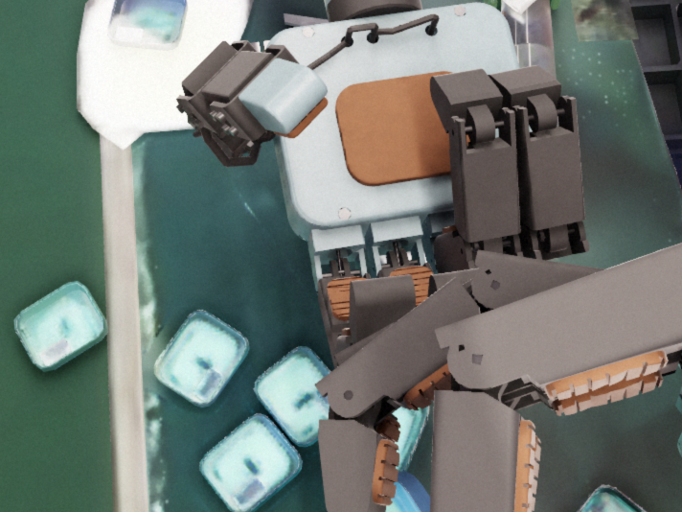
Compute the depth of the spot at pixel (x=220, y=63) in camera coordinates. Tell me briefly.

0.406 metres or so.

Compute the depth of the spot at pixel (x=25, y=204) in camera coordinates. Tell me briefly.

0.600 metres or so.

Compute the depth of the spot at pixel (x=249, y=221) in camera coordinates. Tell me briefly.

0.588 metres or so.

